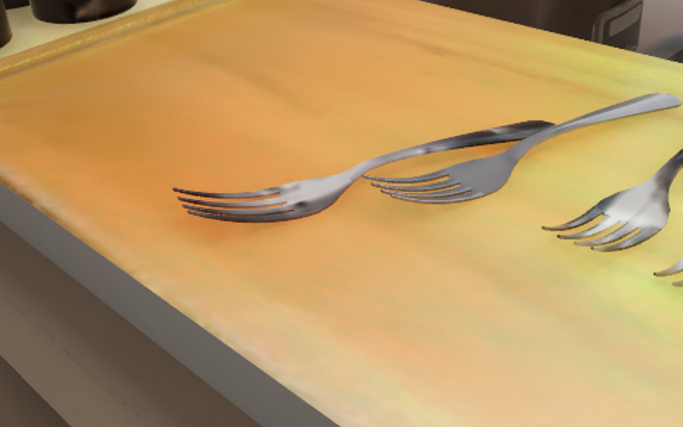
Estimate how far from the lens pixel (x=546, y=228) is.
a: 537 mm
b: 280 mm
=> b
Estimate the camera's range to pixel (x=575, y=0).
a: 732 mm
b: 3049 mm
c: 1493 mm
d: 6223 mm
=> a
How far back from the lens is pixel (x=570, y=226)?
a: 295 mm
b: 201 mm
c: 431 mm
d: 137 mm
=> a
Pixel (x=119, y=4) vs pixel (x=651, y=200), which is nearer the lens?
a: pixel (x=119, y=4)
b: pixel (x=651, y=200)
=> b
